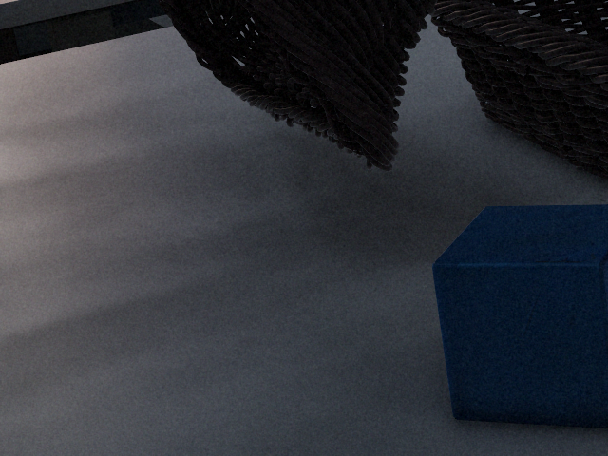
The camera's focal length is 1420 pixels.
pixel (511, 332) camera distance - 40 centimetres.
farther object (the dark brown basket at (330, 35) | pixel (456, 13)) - Pixel (456, 13).
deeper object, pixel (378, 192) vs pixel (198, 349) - Pixel (378, 192).
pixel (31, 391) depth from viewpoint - 49 centimetres.
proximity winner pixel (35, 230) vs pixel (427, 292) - Pixel (427, 292).
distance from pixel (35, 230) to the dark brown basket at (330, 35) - 23 centimetres.
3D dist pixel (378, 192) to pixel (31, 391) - 21 centimetres.
